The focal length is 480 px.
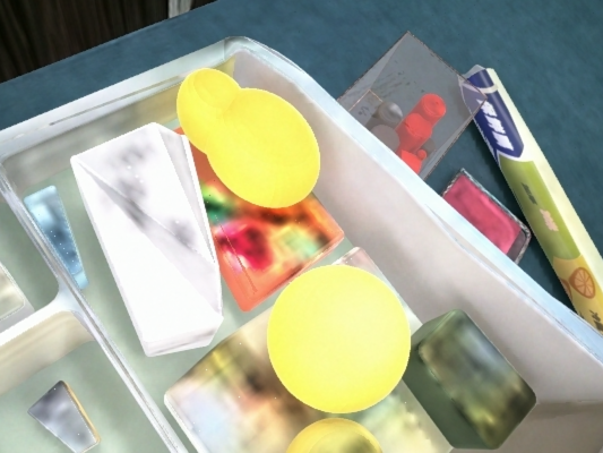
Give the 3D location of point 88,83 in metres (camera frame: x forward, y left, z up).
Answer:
(0.362, 0.161, 0.108)

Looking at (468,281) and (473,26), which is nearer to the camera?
(468,281)

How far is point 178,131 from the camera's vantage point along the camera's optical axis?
0.468ft

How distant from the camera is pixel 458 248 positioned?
0.395ft

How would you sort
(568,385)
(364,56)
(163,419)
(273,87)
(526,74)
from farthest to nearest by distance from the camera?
(526,74), (364,56), (273,87), (568,385), (163,419)

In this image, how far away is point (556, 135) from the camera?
1.579 ft

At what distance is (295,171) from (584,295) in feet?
1.180

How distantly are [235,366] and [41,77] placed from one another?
1.074 ft

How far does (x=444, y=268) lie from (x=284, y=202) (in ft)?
0.155

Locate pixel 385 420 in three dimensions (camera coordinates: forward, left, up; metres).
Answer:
(0.122, -0.022, -0.050)

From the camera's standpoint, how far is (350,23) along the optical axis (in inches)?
18.10

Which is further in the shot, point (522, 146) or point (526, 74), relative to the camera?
point (526, 74)

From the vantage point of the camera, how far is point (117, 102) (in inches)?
5.50

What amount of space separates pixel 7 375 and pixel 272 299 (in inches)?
2.77

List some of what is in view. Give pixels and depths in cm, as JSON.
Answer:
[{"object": "white packet", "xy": [117, 190], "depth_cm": 12.0}, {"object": "yellow toy", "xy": [222, 125], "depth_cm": 11.9}, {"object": "small tapered block", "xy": [57, 417], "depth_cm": 11.3}]

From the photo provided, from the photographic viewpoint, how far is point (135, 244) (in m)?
0.114

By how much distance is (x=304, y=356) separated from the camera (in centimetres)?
9.8

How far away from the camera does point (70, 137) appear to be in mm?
136
